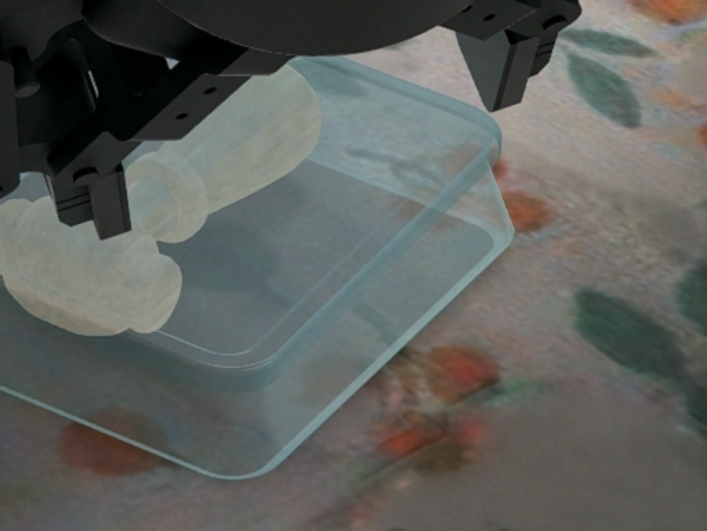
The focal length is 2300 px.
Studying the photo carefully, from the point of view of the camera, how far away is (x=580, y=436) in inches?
21.70

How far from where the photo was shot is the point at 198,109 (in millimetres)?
410

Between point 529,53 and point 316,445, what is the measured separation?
0.122 m

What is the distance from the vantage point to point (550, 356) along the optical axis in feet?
1.888

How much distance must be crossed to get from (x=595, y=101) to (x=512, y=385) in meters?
0.143

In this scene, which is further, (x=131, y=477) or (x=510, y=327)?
(x=510, y=327)

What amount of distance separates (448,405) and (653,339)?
65 mm

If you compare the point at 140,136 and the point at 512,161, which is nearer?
the point at 140,136

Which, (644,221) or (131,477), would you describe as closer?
(131,477)

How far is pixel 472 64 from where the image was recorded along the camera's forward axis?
486 millimetres

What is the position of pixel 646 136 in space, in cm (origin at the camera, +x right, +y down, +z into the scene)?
(8.5, -3.7, 66.7)

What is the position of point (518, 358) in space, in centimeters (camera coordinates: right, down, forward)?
(4.1, 2.3, 57.3)

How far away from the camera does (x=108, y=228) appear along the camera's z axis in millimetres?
465

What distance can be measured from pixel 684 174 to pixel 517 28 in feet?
0.722

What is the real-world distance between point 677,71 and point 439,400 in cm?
18.8

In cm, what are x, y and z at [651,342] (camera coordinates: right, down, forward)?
(7.6, 1.9, 58.6)

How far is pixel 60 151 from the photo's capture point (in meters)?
0.426

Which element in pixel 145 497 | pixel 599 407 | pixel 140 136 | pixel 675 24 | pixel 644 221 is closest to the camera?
pixel 140 136

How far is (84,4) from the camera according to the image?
1.253ft

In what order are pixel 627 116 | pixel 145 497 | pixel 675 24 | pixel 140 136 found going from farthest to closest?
pixel 675 24 → pixel 627 116 → pixel 145 497 → pixel 140 136

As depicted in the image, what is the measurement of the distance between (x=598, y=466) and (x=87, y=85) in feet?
0.551

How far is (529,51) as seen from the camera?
459 mm

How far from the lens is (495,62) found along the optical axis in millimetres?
468
